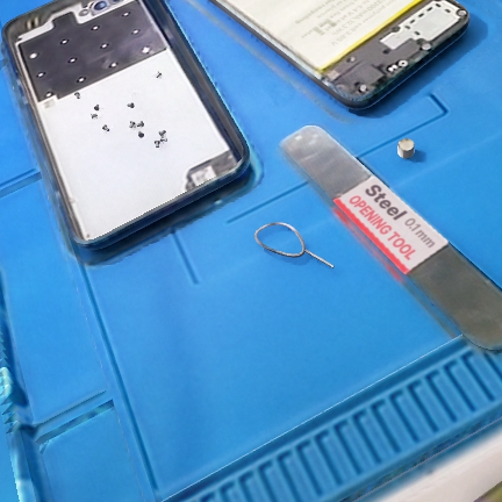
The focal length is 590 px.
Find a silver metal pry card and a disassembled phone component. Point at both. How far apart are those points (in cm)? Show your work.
Silver metal pry card: pixel (489, 315), depth ≈ 18.9 cm
Disassembled phone component: pixel (150, 184), depth ≈ 24.0 cm
Gap in the image plane ≈ 12.9 cm
Depth gap = 24.0 − 18.9 = 5.1 cm
Straight-line distance = √(gap in the image plane² + depth gap²) = √(12.9² + 5.1²) = 13.9 cm
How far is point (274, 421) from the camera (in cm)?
18.7
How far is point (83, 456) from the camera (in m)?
0.19
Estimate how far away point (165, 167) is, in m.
0.24
